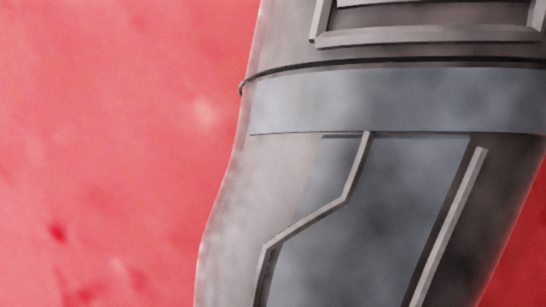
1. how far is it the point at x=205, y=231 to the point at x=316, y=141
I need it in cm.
2.7 centimetres
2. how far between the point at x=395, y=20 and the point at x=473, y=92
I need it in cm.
1.4 centimetres
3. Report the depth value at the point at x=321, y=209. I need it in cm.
4.9 centimetres
